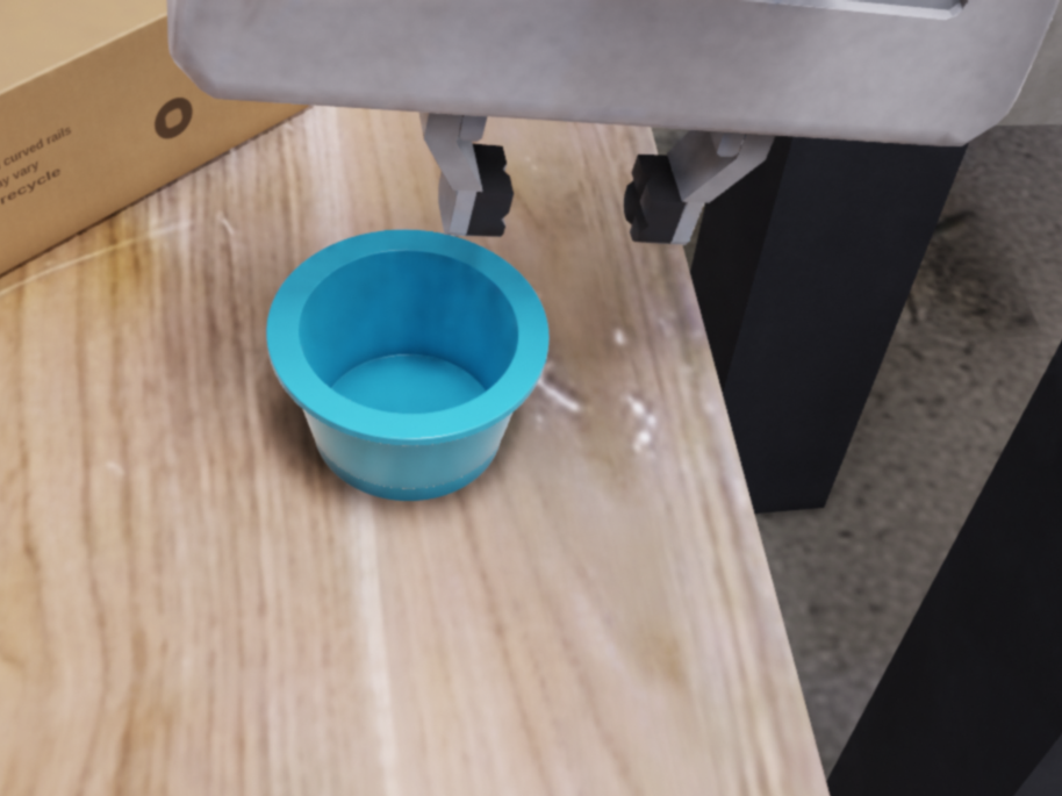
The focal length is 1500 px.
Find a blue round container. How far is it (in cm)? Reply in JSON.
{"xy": [414, 363], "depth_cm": 45.0}
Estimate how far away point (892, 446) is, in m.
1.553
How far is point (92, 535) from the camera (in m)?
0.403
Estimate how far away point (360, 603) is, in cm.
40.1
